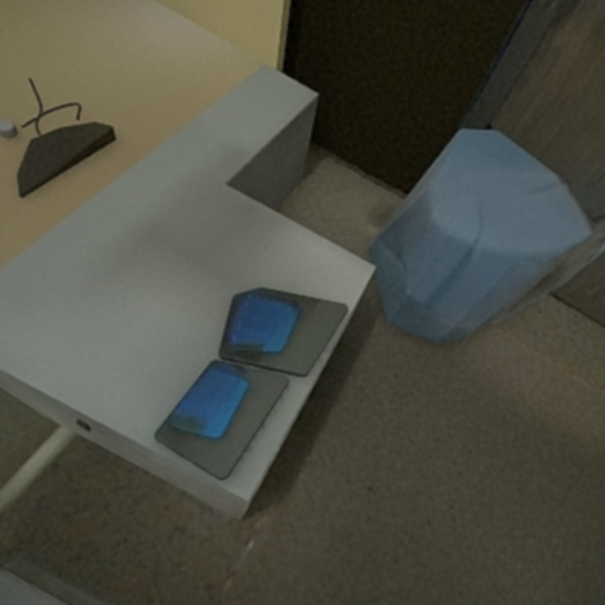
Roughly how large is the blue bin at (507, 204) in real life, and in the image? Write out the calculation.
Real size: about 50.3 cm
Edge pixels: (408, 331), (540, 162)
Apparent size = sqrt((540 - 408)^2 + (331 - 162)^2) = 214 px
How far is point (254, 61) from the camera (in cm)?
110.1
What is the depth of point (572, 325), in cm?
136.2
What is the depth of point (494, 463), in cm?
108.0
